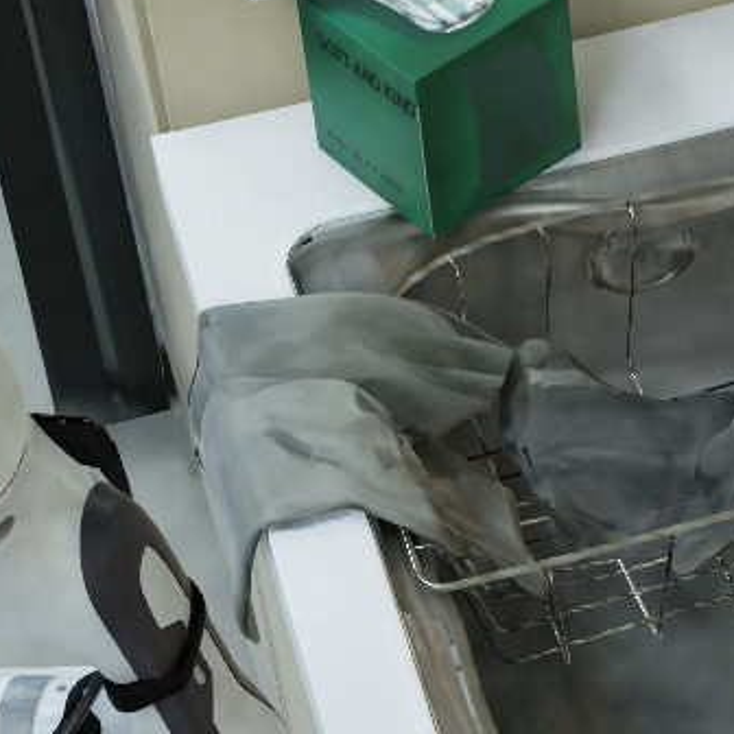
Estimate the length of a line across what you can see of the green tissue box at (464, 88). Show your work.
Actual size ≈ 17.0 cm
Opposite edges: (314, 126), (574, 61)
Size in the image = sqrt((574 - 314)^2 + (126 - 61)^2) = 268 px
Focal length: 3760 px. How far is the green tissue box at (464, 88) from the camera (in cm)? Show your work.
Depth = focal length * actual size / size in the image = 3760 * 17.0 / 268 = 238.5 cm
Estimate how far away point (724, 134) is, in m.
2.306
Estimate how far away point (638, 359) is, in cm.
237.2
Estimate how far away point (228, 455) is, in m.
2.135
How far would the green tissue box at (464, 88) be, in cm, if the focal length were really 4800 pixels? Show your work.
Depth = focal length * actual size / size in the image = 4800 * 17.0 / 268 = 304.5 cm
